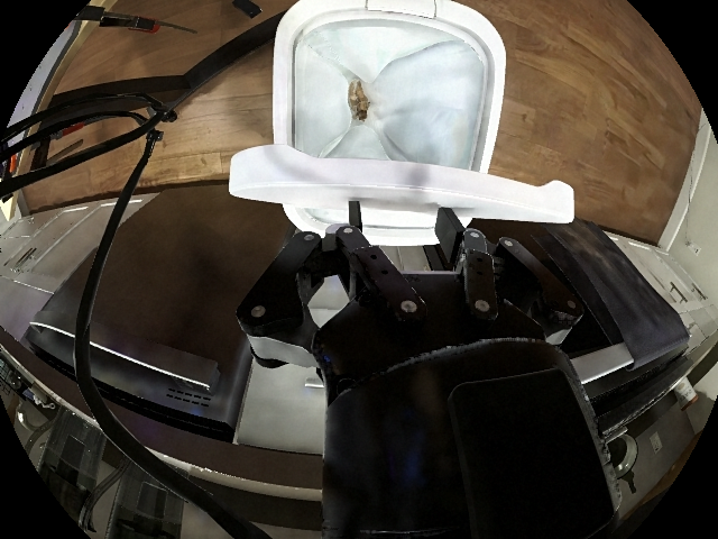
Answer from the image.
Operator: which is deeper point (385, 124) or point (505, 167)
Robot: Point (505, 167).
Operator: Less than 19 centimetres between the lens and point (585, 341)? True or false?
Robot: False.
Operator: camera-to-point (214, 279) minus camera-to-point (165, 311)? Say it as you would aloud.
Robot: Eight centimetres.
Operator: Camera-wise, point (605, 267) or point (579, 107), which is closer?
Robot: Point (605, 267).
